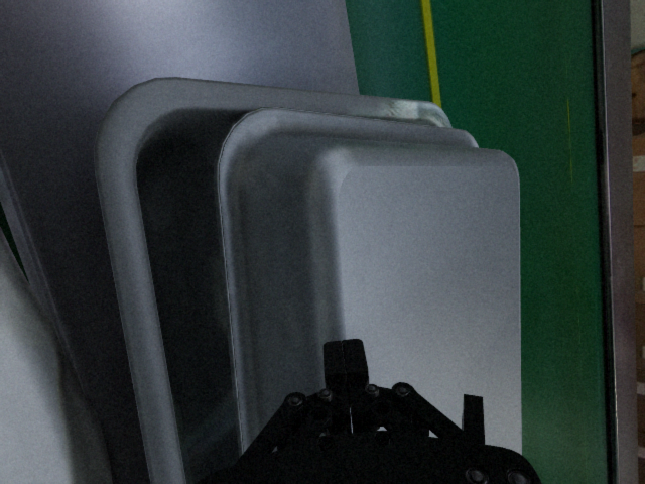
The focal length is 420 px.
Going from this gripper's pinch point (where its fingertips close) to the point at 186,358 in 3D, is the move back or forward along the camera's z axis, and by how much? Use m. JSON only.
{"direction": "forward", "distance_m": 0.065}

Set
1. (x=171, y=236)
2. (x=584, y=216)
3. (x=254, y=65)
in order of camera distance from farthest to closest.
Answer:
1. (x=584, y=216)
2. (x=254, y=65)
3. (x=171, y=236)

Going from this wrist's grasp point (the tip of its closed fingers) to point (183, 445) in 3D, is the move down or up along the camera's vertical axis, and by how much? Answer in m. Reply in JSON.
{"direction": "down", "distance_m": 0.069}

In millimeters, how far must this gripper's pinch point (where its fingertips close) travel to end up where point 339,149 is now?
89

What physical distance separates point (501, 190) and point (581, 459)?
917 millimetres

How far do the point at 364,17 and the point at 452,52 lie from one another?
15.5cm

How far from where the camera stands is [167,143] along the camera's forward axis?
21.6cm

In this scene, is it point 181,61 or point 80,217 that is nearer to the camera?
point 80,217

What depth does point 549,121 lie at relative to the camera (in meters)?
0.71

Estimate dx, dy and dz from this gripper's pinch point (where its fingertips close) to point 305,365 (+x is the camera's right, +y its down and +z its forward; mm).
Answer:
(-16, 11, 21)

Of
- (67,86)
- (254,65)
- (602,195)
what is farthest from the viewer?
(602,195)

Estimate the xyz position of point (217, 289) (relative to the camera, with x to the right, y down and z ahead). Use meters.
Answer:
(-0.062, 0.028, 0.247)

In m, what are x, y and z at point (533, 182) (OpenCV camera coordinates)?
(0.336, -0.095, 0.667)

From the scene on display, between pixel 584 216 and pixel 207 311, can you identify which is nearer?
pixel 207 311

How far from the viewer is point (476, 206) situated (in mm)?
271

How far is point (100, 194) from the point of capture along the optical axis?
6.31 inches

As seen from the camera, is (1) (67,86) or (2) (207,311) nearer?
(1) (67,86)

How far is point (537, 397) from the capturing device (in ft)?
2.34

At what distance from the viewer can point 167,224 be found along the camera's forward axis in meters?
0.23

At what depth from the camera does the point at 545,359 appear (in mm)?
735

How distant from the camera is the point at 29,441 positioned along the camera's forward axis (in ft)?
0.58

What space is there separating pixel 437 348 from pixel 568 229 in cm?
69.2

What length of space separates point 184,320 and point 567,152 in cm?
79.3

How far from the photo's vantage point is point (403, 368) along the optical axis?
22.3cm

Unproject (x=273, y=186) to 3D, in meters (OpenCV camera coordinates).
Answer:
(-0.022, -0.025, 0.189)

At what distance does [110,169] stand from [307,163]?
0.08m

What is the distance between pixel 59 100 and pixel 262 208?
0.10 metres
